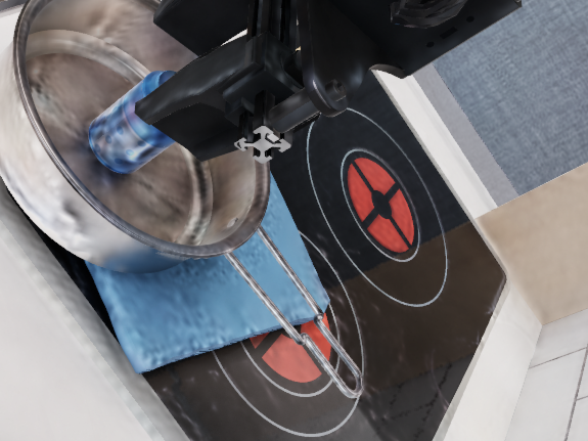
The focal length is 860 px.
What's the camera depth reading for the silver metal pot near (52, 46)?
28.6 centimetres.
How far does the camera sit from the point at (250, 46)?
21.9 centimetres.
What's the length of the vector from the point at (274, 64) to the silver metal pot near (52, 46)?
10.4 centimetres.
